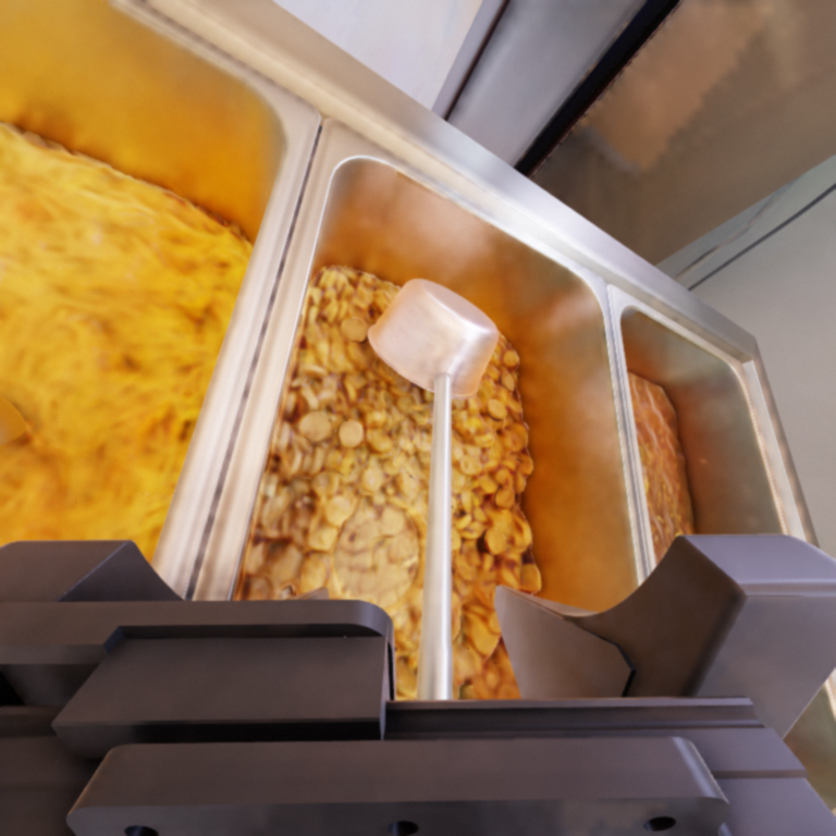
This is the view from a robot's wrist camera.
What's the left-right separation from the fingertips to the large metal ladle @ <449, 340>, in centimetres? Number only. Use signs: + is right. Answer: 3.0
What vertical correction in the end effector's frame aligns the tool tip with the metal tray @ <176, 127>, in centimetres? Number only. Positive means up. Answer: 24.0
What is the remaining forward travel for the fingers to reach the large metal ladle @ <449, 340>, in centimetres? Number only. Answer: 17.1
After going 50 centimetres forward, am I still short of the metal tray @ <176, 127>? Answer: No.
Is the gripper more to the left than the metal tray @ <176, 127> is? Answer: No.
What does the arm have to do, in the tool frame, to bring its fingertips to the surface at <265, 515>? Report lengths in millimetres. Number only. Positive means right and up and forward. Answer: (-120, -47, 114)
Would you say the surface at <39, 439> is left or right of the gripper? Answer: left
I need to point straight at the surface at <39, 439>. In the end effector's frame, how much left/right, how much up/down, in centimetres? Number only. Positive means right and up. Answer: (-24.6, 3.3)
